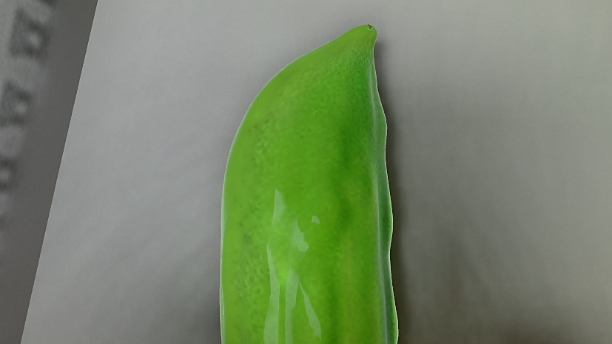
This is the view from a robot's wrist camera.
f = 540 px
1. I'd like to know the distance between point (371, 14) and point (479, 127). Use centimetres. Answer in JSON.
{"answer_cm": 4.8}
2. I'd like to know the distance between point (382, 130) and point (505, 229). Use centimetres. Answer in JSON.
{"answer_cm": 5.1}
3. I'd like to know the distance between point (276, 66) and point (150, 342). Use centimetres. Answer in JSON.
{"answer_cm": 9.9}
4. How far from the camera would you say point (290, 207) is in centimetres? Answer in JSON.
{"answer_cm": 12.3}
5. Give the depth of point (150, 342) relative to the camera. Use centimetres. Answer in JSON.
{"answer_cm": 17.4}
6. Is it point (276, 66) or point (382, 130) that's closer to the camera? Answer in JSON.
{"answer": "point (382, 130)"}
